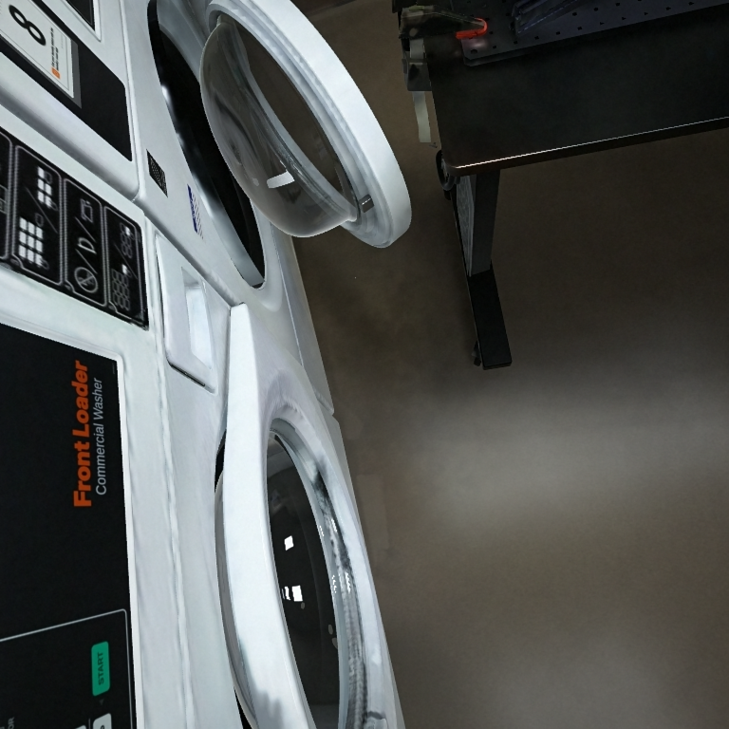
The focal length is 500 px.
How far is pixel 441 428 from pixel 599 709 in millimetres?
655

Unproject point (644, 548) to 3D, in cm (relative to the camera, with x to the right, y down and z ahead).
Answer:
(61.6, 40.3, 109.4)

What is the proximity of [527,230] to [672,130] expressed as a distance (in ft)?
2.856

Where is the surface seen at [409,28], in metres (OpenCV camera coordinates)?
(0.056, -0.420, 0.622)

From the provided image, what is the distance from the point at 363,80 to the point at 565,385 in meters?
1.226

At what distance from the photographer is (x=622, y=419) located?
46.95 inches

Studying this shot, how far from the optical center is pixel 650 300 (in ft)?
4.194

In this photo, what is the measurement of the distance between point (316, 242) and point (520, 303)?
0.622 metres

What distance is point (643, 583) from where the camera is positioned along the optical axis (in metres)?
1.073

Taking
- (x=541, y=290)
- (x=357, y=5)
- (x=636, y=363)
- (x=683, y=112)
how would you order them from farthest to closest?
(x=357, y=5)
(x=541, y=290)
(x=636, y=363)
(x=683, y=112)

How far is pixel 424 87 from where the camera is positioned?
2.285 ft

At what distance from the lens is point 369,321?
1.388 meters

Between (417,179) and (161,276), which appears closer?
(161,276)

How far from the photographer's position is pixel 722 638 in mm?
1018

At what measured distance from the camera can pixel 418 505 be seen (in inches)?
47.32

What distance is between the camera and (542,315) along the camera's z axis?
131.2cm

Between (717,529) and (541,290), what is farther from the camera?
(541,290)

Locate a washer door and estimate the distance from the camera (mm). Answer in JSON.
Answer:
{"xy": [295, 171], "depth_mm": 762}
